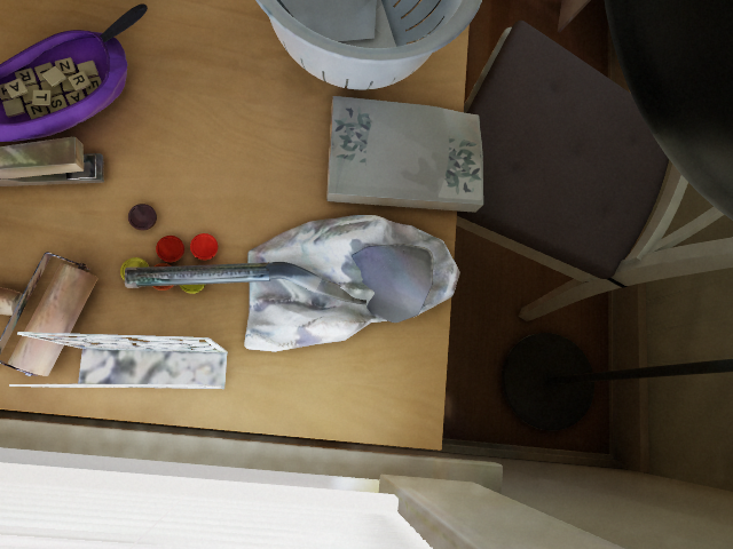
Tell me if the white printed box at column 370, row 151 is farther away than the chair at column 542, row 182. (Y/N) N
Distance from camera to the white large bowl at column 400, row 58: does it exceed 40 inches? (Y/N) N
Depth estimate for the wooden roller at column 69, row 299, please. 22.5 inches
